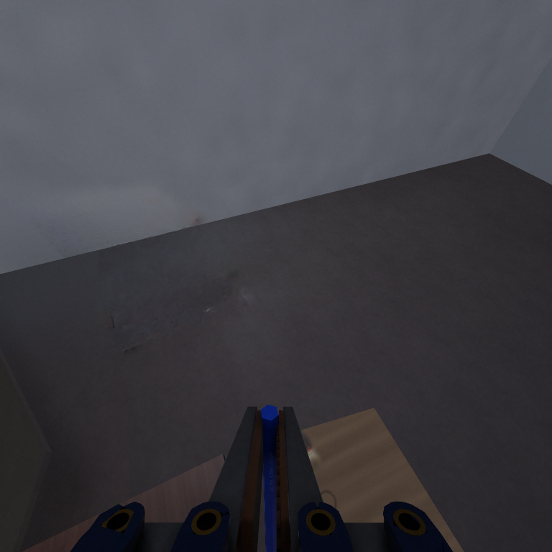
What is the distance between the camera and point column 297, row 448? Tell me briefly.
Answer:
Looks like 8.5 centimetres.
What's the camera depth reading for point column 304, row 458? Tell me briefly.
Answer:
8.0 centimetres or so.
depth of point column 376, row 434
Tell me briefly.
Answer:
Close to 60.8 centimetres.
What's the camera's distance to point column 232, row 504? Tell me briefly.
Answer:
6.2 centimetres, roughly.
